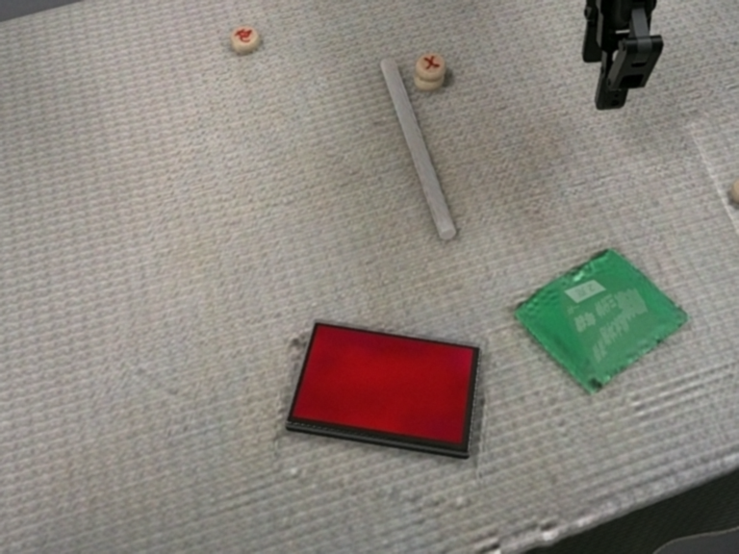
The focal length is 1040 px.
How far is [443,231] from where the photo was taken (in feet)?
2.58

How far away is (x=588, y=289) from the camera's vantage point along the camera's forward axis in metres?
0.76

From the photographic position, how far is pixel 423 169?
818 millimetres

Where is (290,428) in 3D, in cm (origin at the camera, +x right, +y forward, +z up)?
(-5.4, 70.6, -10.2)

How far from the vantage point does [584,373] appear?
728mm

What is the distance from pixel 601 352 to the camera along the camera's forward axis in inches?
28.96

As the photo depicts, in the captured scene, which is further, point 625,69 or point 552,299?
point 552,299

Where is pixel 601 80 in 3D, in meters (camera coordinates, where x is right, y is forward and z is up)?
(0.170, 0.764, 0.144)

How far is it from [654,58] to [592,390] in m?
0.23

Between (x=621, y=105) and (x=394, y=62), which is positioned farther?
(x=394, y=62)

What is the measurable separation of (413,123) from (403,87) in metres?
0.04

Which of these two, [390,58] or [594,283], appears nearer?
[594,283]

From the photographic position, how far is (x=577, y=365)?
0.73 meters

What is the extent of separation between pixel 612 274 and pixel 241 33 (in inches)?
15.06

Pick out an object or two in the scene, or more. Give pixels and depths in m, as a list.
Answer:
- green packet [598,337]: 0.740 m
- grey stick [397,89]: 0.864 m

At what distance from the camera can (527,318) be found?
2.464ft

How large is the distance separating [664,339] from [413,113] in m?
0.27

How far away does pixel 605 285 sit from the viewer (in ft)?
2.51
